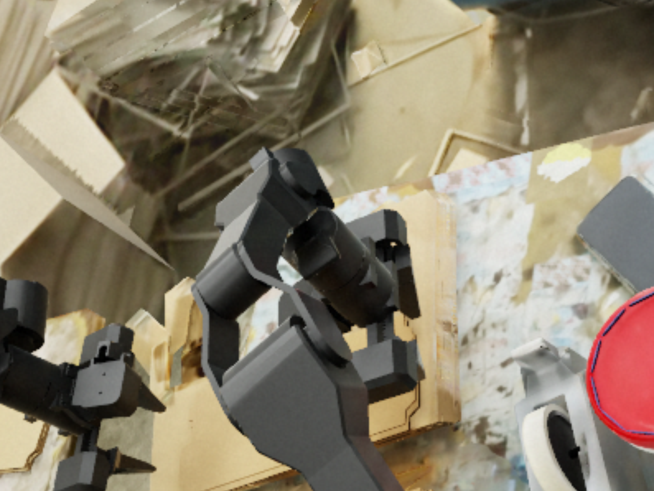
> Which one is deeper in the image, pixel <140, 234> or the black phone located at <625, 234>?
pixel <140, 234>
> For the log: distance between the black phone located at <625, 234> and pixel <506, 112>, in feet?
4.1 feet
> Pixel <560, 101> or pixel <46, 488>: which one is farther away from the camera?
pixel <560, 101>
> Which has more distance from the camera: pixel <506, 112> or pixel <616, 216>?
pixel <506, 112>
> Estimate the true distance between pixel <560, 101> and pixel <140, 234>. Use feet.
3.5 feet
